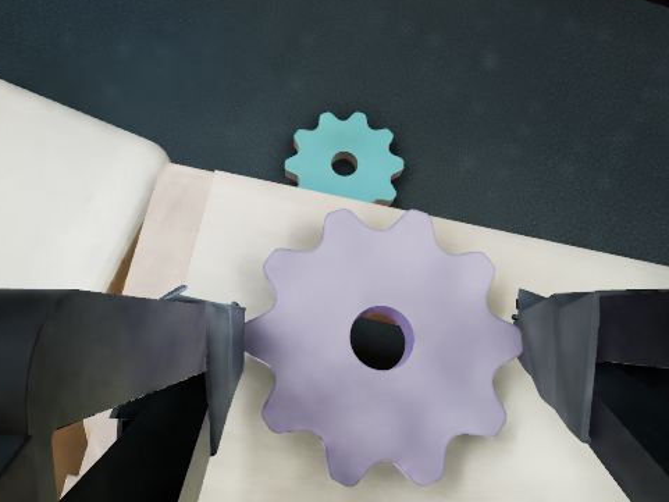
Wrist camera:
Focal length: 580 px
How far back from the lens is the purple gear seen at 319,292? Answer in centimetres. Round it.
Looking through the camera, the purple gear seen at 319,292 is about 11 centimetres away.
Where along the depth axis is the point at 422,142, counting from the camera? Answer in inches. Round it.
The point at 422,142 sits 11 inches from the camera.
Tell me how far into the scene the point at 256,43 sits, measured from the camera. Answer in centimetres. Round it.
The distance from the camera to the point at 256,43 is 28 centimetres.
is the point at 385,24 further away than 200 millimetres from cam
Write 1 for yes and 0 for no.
1
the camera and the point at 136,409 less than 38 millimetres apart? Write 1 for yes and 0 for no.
0
